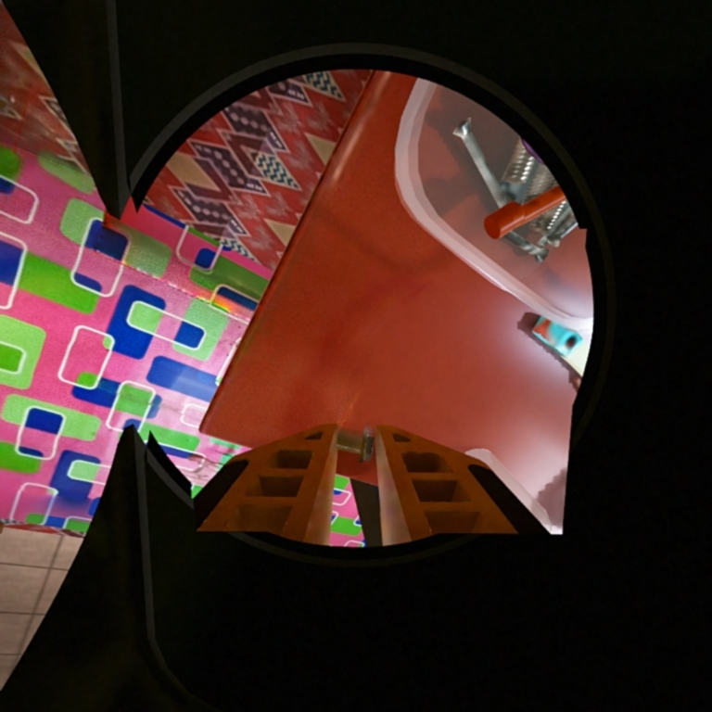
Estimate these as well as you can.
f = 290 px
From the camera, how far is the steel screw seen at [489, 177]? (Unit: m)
0.118 m.
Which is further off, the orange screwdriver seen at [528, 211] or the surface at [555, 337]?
The surface at [555, 337].
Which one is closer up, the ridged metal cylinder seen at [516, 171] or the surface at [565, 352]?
The ridged metal cylinder seen at [516, 171].
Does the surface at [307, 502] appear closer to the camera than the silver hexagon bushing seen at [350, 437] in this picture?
Yes.
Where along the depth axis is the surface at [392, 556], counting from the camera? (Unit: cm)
1.5 cm.
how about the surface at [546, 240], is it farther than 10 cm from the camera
Yes.
